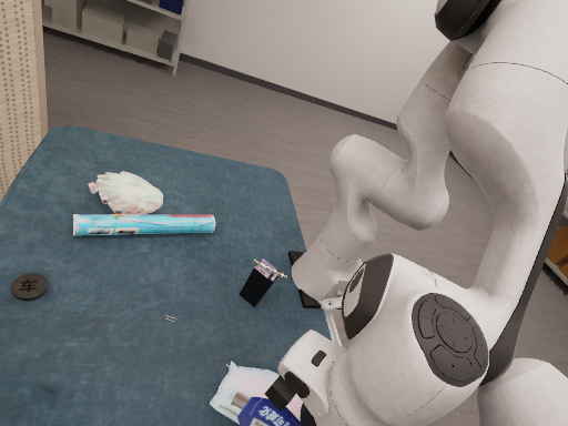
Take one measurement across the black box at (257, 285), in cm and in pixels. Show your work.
Physical size ≈ 5.2 cm
Edge pixels: (247, 278), (267, 292)
Size in the image = √((267 - 247)² + (292 - 278)²) = 24 px
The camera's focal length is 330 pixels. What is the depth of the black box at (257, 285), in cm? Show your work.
Distance = focal length × physical size / size in the image = 330 × 5.2 / 24 = 71.5 cm
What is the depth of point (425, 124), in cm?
55.0
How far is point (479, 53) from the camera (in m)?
0.348
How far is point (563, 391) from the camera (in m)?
0.342
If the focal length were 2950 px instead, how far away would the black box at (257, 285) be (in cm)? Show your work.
Distance = focal length × physical size / size in the image = 2950 × 5.2 / 24 = 639.2 cm
